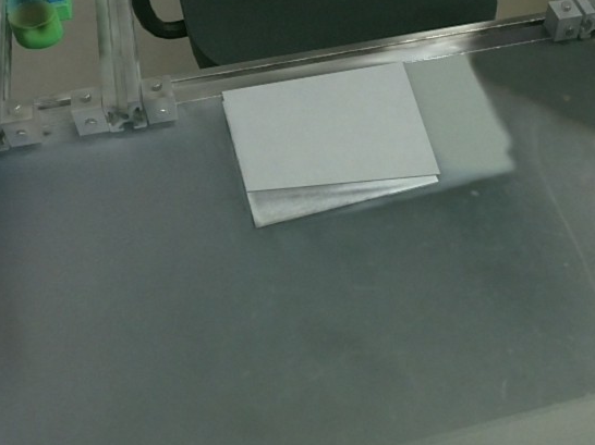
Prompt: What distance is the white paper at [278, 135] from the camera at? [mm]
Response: It's roughly 692 millimetres from the lens.

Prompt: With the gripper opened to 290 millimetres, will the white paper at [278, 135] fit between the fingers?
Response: yes

